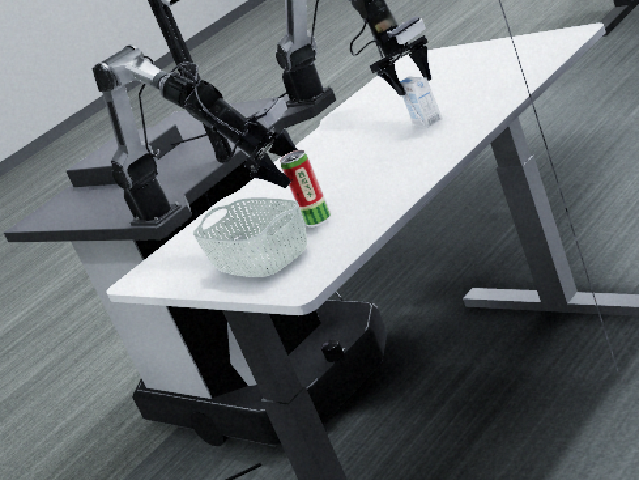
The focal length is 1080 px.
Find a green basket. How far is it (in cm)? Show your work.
Location: (214, 253)
Endpoints: (205, 253), (303, 221)
Size in the image = sqrt((303 - 205)^2 + (253 - 221)^2) = 103 px
Actual size: about 20.6 cm
Distance = focal length * actual size / size in the image = 1080 * 20.6 / 103 = 216.0 cm
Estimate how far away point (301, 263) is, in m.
2.007
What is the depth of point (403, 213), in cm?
202.0
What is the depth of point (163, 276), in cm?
222.5
